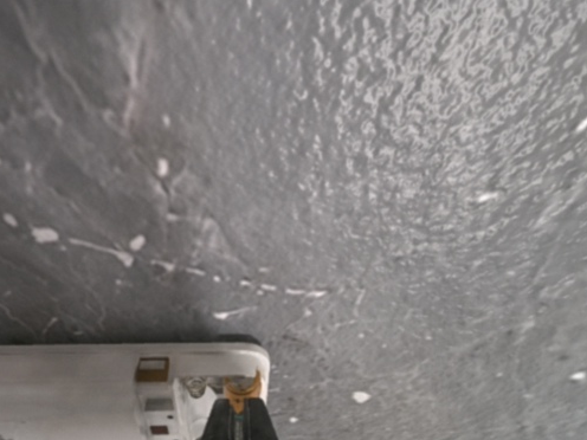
Which lies at a shorter distance from the camera: the white remote control at (113, 421) or point (118, 109)? Answer: point (118, 109)
Find the distance between point (579, 310) and the white remote control at (113, 421). In mm, please. Say it as you would aloud. Answer: one hundred thirty-one millimetres
Quick one: depth of point (104, 209)? In mm, please. Say it as you would aloud. Answer: seventy-six millimetres
Range to point (471, 142)? In mm, please. Say it as you would aloud. Answer: seventy-nine millimetres
Guess how far point (529, 72) is from the lens. In mm, please. Say it as you would aloud. Answer: seventy-two millimetres
